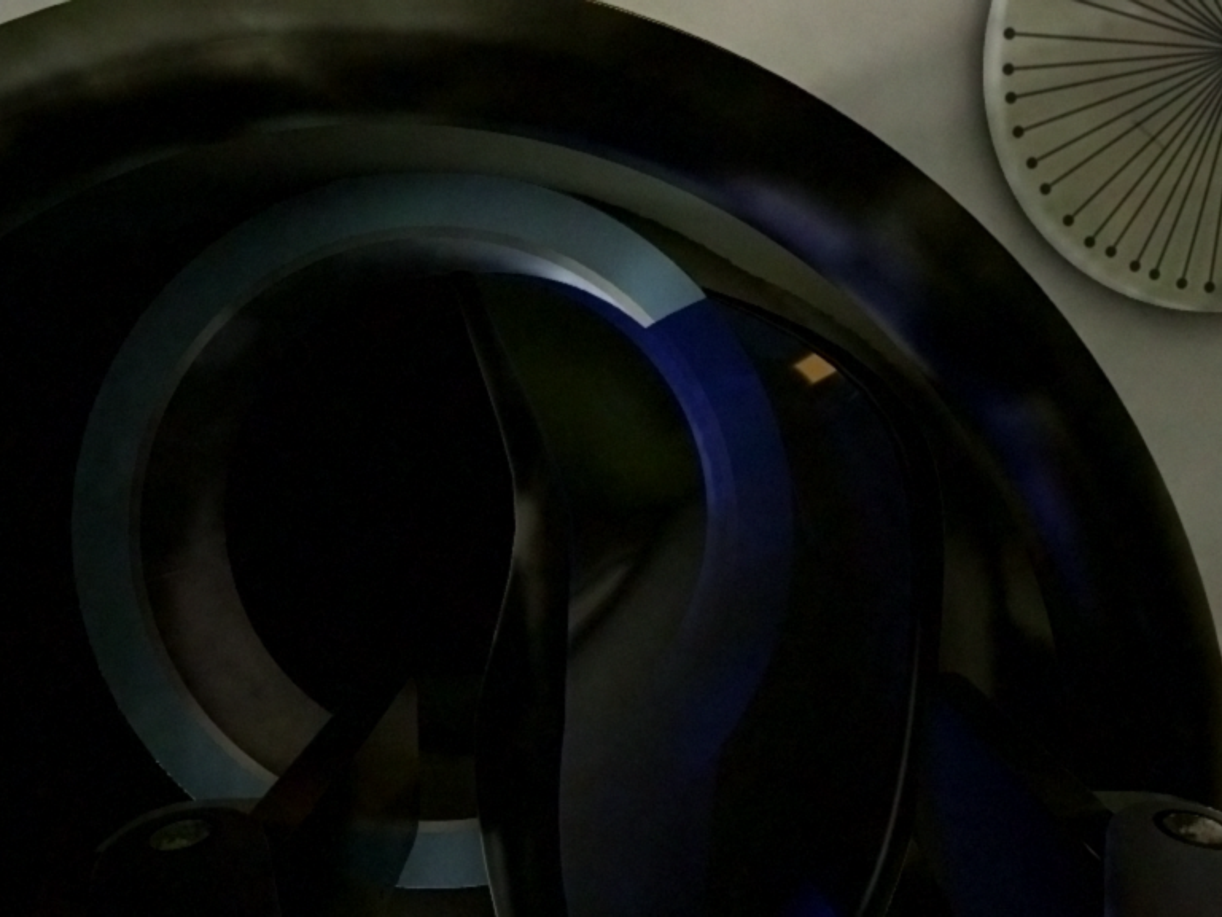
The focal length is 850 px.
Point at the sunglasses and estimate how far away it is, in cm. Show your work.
Location: (694, 499)
Edge pixels: (504, 593), (944, 593)
Size in pixels = 944 - 504 = 440 px
Actual size ~ 5.3 cm
Depth = focal length * actual size / size in pixels = 850 * 5.3 / 440 = 10.2 cm
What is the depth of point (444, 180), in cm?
11.1
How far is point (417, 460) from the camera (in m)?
0.144
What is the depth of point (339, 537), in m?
0.145
